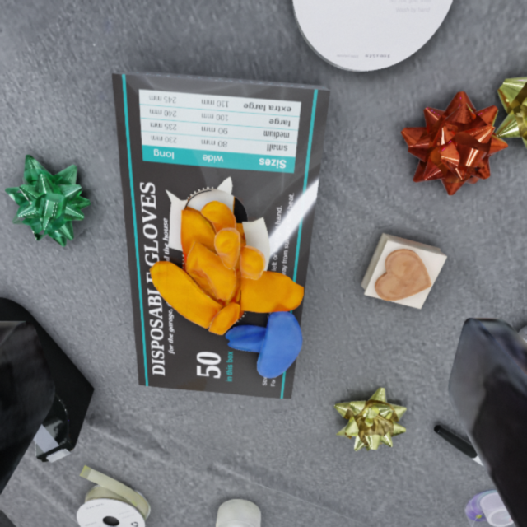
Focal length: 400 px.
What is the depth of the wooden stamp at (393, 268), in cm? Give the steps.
Real size ≈ 5.4 cm
Edge pixels: (369, 262), (435, 280)
Size in pixels = sqrt((435 - 369)^2 + (280 - 262)^2) = 68 px
Depth = focal length * real size / size in pixels = 400 * 5.4 / 68 = 31.8 cm
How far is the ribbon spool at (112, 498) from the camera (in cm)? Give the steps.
Real size ≈ 7.6 cm
Edge pixels: (85, 496), (148, 501)
Size in pixels = sqrt((148 - 85)^2 + (501 - 496)^2) = 63 px
Depth = focal length * real size / size in pixels = 400 * 7.6 / 63 = 48.3 cm
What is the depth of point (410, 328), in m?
0.36
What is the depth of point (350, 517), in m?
0.48
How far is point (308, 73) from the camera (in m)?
0.28
